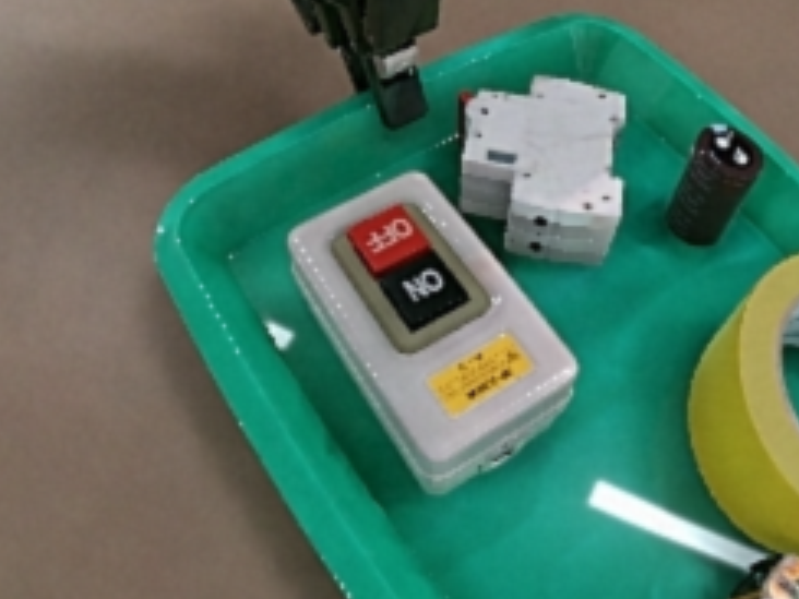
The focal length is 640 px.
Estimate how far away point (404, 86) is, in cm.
26.7
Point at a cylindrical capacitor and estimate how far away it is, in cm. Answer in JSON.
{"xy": [728, 162], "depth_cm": 23.5}
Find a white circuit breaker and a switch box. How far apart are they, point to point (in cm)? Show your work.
White circuit breaker: at (568, 122), depth ≈ 26.2 cm
Switch box: at (486, 368), depth ≈ 19.4 cm
Difference across the image ≈ 10.9 cm
Depth difference = 26.2 − 19.4 = 6.8 cm
Straight-line distance = √(difference across the image² + depth difference²) = √(10.9² + 6.8²) = 12.8 cm
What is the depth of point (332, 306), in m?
0.204
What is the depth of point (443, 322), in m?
0.199
